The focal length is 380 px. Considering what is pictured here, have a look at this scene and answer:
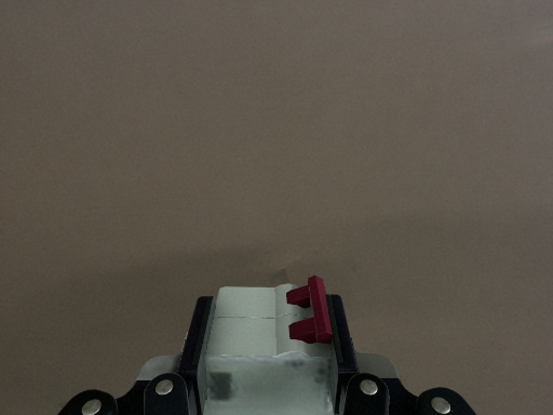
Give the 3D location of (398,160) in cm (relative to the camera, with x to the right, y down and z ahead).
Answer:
(6.5, -2.5, 20.3)

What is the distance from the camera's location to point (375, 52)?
0.178m

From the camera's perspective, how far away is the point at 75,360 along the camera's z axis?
28.6 centimetres

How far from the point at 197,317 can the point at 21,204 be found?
15.2 cm

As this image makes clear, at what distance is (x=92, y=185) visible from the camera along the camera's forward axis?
8.44 inches

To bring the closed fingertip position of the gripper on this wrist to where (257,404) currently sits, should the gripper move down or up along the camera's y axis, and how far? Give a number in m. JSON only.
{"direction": "down", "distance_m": 0.031}

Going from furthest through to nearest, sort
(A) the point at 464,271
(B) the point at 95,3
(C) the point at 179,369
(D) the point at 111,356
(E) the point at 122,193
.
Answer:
(D) the point at 111,356 → (A) the point at 464,271 → (E) the point at 122,193 → (B) the point at 95,3 → (C) the point at 179,369

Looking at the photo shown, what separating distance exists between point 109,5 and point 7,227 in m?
0.147

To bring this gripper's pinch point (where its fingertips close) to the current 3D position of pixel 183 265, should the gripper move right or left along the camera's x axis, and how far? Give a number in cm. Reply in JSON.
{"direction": "left", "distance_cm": 5.6}

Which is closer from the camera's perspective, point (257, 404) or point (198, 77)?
point (257, 404)

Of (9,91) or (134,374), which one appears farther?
(134,374)

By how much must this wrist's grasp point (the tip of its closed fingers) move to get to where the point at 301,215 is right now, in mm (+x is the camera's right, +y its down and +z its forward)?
(18, -37, 64)

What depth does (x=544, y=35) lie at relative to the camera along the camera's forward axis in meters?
0.173

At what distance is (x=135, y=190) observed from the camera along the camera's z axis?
215 millimetres

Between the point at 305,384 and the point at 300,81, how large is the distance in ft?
0.437

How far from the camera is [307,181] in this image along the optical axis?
21.0cm

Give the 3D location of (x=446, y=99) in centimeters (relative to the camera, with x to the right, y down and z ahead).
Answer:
(8.4, -5.3, 18.7)

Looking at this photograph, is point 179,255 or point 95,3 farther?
point 179,255

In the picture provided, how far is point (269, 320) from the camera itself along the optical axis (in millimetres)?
145

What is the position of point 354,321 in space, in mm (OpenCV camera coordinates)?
(53, 78, 260)

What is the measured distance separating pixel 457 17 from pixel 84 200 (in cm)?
21.3

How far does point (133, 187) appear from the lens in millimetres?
214

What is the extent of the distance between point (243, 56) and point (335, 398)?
14.9cm

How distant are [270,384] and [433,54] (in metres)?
0.160

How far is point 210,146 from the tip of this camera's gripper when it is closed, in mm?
93

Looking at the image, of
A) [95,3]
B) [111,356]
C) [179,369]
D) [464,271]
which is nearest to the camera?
[179,369]

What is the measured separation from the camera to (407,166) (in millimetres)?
205
